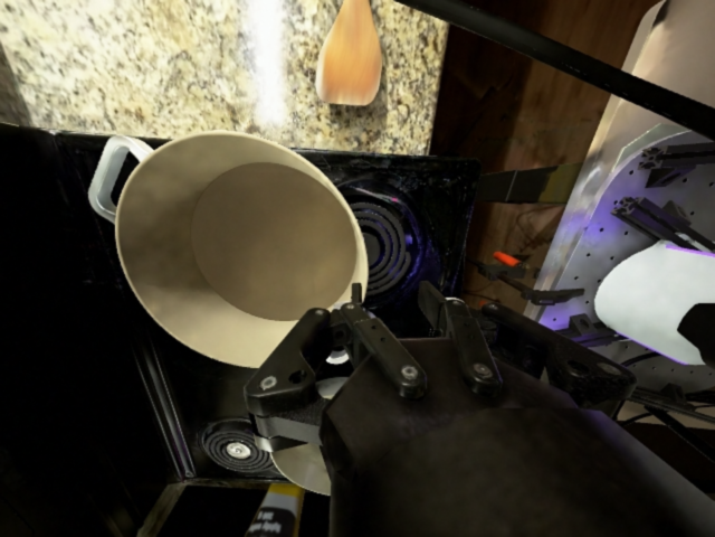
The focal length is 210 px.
- What left/right and up/down correction puts the pot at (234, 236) dead ahead of the jaws, in millimeters? Just the number. Count right and up as positive.
= -186, 24
- How far do the fingertips need to slide left or right to match up with the wooden utensil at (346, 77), in millimeters? Just the number. Use signs: + is right.
= -32
- The pot: how far in front of the fingers, along the direction the hand points, in millimeters? Just the number.
= 130
- Vertical offset of the wooden utensil w.r.t. gripper axis, tool frame. Measure in millimeters. Just the number. Positive means up.
= 226
- Q: lateral offset of point (244, 375) from the end effector's fingertips. Measure in millimeters. Just the number. Positive means right.
= -243
